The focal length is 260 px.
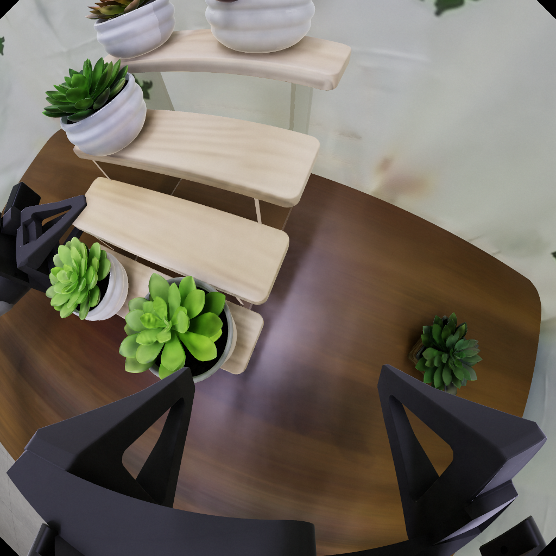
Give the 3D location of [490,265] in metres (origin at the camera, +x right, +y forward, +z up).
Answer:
(0.292, 0.278, 0.017)

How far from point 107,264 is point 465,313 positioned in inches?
14.73

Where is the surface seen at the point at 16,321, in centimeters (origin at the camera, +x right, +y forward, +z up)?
(-40.9, 25.8, -6.7)

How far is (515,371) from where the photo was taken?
237mm

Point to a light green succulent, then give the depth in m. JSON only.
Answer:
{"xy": [102, 287], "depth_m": 0.181}

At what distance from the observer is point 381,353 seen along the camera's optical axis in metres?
0.252

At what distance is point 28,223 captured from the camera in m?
0.166

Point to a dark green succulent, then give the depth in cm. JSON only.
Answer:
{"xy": [435, 354], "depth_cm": 20.4}

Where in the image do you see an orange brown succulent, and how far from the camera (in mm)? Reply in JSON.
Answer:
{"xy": [144, 18], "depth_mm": 92}

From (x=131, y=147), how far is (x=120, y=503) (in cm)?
19.5

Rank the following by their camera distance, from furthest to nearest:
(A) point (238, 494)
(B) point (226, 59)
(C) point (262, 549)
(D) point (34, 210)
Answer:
(A) point (238, 494) → (D) point (34, 210) → (B) point (226, 59) → (C) point (262, 549)

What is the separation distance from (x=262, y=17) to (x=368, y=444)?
351 millimetres

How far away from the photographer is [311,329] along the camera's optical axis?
10.23 inches

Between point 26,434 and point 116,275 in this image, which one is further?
point 26,434

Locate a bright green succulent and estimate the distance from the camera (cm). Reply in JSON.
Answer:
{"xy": [202, 313], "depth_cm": 15.4}

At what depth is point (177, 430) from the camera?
90mm

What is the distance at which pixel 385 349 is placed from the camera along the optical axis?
0.830 feet

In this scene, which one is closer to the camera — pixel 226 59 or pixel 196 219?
pixel 226 59

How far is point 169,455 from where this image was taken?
81mm

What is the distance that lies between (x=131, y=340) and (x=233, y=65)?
6.95 inches

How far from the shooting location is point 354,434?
22.9 centimetres
